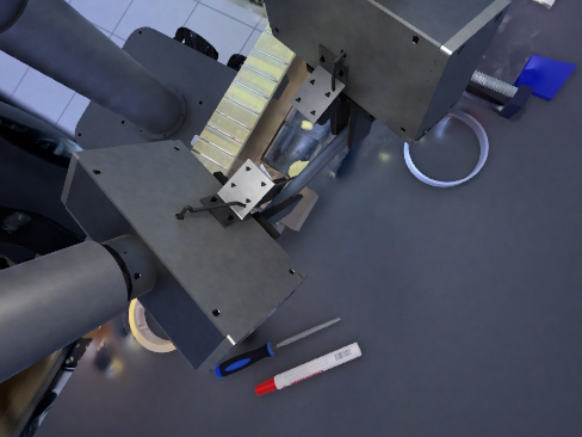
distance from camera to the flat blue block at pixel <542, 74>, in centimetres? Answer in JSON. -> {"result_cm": 43.4}
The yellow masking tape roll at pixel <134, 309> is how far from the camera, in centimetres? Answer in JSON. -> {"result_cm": 49.1}
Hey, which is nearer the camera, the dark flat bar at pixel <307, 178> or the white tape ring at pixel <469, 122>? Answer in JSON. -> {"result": "dark flat bar"}
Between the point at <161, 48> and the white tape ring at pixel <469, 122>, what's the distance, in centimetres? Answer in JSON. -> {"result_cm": 109.6}
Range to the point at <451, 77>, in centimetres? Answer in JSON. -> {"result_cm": 17.5}
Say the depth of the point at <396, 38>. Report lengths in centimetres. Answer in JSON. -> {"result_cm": 16.9}
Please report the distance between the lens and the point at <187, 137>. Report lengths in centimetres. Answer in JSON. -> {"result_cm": 112.0}
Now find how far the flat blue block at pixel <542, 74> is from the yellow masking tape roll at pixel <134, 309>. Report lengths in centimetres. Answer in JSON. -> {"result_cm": 63.2}
